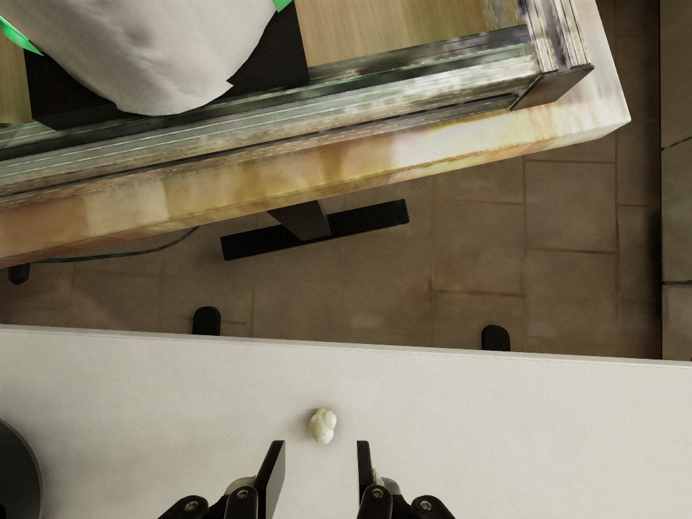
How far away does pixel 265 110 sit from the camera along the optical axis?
18.2cm

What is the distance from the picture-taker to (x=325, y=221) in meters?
0.64

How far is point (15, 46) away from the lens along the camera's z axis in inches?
8.89

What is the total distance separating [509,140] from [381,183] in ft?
0.34

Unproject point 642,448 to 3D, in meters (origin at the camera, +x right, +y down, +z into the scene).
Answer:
(0.215, 0.137, 0.201)

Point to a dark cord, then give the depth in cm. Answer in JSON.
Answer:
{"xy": [55, 259], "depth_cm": 50.6}

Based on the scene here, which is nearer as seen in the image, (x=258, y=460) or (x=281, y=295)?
(x=258, y=460)

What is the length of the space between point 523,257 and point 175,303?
3.997 ft

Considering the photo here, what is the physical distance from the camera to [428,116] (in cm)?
20.6

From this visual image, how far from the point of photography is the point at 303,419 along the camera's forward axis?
204 mm

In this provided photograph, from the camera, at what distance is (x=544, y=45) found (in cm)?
18.4

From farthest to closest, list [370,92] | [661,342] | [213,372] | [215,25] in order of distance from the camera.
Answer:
[661,342]
[213,372]
[370,92]
[215,25]

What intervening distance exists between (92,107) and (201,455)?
24.3 centimetres

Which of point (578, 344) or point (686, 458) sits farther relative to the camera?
point (578, 344)

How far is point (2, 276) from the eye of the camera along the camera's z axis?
0.97 metres

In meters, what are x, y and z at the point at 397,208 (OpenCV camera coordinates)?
(0.156, -0.156, 0.843)

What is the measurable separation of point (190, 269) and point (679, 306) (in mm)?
1556

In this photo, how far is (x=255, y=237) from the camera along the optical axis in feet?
2.76
